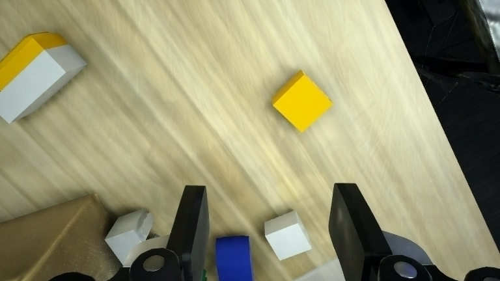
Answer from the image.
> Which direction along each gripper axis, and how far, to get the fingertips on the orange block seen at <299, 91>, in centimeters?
2.9 centimeters right, then 1.1 centimeters up, then 12.4 centimeters forward
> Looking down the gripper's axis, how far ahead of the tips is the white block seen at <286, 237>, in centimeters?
Approximately 12.3 centimeters
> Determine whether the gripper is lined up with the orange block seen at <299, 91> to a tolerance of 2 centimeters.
No
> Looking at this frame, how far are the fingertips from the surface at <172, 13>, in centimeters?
Approximately 17.6 centimeters
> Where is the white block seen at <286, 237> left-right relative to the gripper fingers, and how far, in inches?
1.0 inches right
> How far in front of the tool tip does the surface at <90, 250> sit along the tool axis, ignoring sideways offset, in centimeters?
Approximately 10.3 centimeters
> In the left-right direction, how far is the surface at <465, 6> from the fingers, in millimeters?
196 millimeters right
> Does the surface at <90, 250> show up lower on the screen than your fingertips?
Yes
